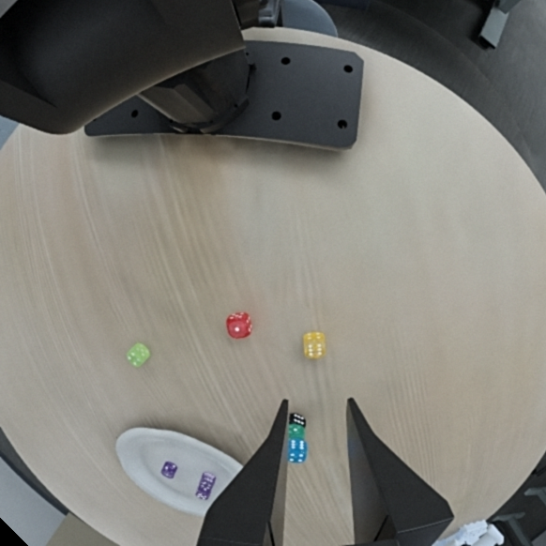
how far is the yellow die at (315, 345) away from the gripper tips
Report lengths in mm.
51 millimetres
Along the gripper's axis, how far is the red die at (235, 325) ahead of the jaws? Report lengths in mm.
50 millimetres
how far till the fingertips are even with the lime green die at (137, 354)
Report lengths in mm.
49 millimetres
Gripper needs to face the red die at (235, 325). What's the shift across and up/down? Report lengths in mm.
left: 50 millimetres, up: 25 millimetres
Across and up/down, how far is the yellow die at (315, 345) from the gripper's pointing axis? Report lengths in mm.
right: 1 millimetre, up: 11 millimetres
